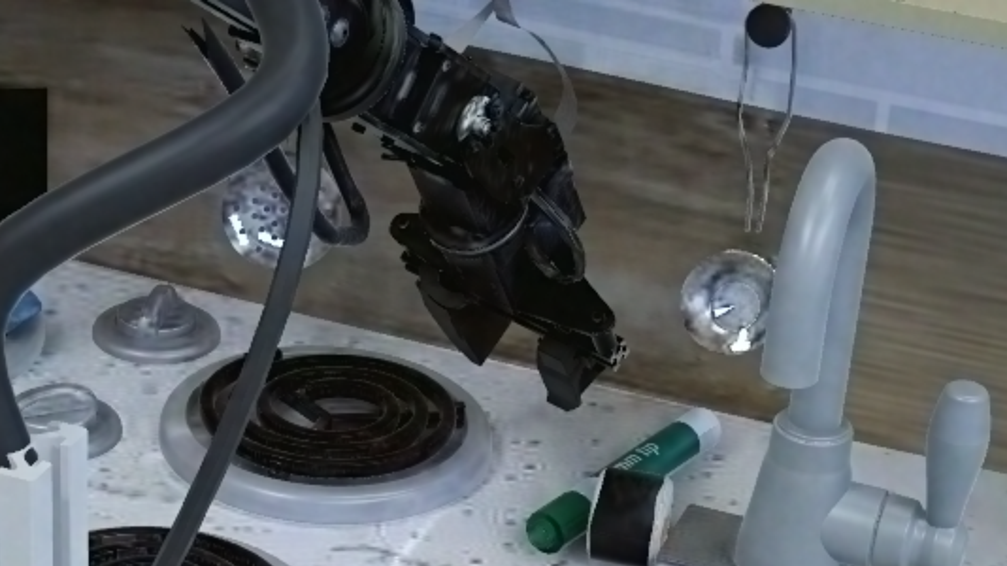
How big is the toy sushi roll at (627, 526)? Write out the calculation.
Real span ≈ 3.5 cm
Edge pixels: (621, 565), (637, 472)
Apparent span = √((637 - 621)² + (565 - 472)²) = 94 px
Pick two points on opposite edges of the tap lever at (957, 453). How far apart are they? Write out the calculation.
Real span ≈ 2.1 cm
Edge pixels: (926, 453), (986, 453)
Apparent span = 986 - 926 = 60 px
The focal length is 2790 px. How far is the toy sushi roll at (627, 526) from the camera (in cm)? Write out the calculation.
Depth = focal length · real span / apparent span = 2790 · 3.5 / 94 = 103.9 cm
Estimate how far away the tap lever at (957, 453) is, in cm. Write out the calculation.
Depth = focal length · real span / apparent span = 2790 · 2.1 / 60 = 97.7 cm
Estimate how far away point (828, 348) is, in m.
0.983
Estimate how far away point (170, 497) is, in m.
1.079
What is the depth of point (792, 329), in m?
0.907
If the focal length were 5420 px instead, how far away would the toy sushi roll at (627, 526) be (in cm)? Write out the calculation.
Depth = focal length · real span / apparent span = 5420 · 3.5 / 94 = 201.8 cm
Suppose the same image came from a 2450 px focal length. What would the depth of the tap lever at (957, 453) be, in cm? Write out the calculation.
Depth = focal length · real span / apparent span = 2450 · 2.1 / 60 = 85.8 cm
